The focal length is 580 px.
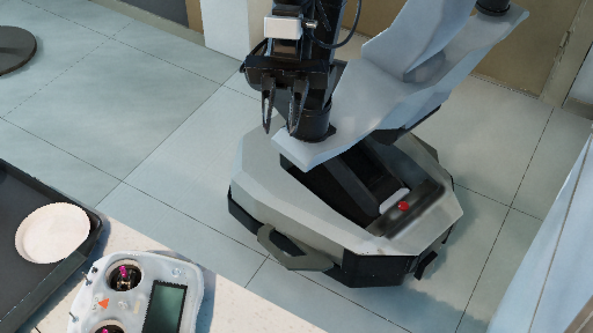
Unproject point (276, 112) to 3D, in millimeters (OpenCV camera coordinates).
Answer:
(-79, -210, 2282)

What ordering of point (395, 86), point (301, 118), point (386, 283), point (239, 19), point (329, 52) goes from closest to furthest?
point (329, 52)
point (301, 118)
point (395, 86)
point (386, 283)
point (239, 19)

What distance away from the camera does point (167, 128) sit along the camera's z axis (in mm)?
2212

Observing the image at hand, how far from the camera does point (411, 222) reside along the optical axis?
160.7cm

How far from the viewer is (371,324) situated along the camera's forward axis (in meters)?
1.700

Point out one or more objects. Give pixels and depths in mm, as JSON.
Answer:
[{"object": "paper dish", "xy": [42, 245], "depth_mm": 852}]

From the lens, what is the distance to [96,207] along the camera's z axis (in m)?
1.960

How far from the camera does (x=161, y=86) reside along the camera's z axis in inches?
93.39

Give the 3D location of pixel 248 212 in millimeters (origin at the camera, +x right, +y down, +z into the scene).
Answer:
(-143, 136, 1745)

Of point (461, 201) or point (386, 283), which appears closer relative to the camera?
point (386, 283)

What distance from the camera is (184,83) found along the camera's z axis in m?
2.384

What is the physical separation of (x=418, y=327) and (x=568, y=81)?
3.863 ft

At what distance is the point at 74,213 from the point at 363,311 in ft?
3.469

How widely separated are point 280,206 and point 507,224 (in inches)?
31.98

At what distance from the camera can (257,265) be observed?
71.81 inches

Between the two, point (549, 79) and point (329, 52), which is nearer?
point (329, 52)

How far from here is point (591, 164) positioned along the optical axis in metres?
0.948

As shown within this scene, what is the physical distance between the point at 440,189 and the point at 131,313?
1156mm
